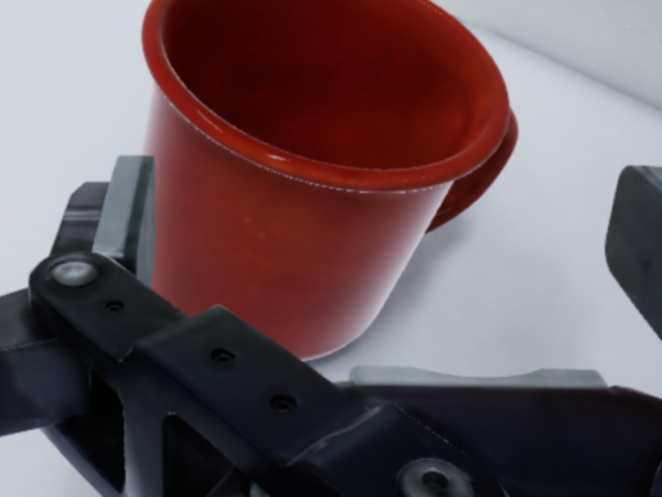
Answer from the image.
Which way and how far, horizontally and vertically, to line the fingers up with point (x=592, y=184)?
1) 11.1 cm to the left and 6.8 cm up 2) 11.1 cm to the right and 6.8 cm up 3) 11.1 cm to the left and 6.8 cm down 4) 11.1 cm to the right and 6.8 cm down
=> 4) 11.1 cm to the right and 6.8 cm down
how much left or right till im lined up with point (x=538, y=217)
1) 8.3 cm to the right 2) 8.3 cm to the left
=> 1) 8.3 cm to the right
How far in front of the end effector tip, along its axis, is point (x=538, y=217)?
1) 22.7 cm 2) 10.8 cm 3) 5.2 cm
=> 2) 10.8 cm
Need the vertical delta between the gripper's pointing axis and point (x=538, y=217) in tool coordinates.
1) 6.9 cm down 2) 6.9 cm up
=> 1) 6.9 cm down
